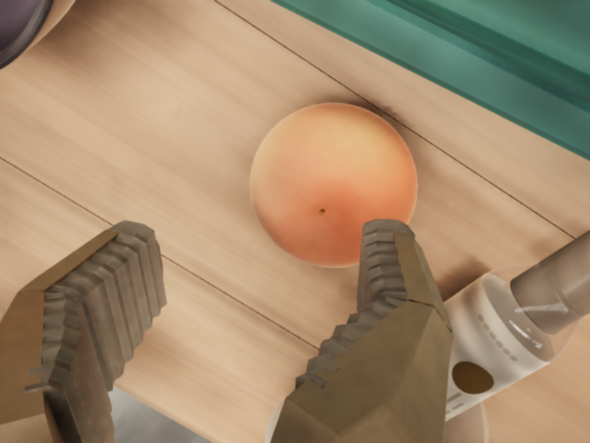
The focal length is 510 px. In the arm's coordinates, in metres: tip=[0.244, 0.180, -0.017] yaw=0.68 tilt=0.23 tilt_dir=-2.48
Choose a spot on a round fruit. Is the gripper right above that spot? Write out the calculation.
Round fruit: pixel (346, 163)
Going straight down, the gripper lands at: (302, 209)
Error right in the image ≈ 0.016 m
Error up in the image ≈ 0.022 m
Image right, in the arm's axes = (cos(yaw), sin(yaw)) = (cos(0.68), sin(0.68)) = (0.778, 0.629)
Image up, in the arm's axes = (-sin(yaw), cos(yaw)) = (-0.629, 0.778)
Move = error right * image right + error up * image up = 0.016 * (0.778, 0.629) + 0.022 * (-0.629, 0.778) = (-0.001, 0.027) m
Goal = tip + move = (0.244, 0.180) + (-0.001, 0.027) = (0.243, 0.207) m
Distance to move = sqrt((-0.001)^2 + 0.027^2) = 0.027 m
Lined up (within 0.02 m)? 0.027 >= 0.02, so no
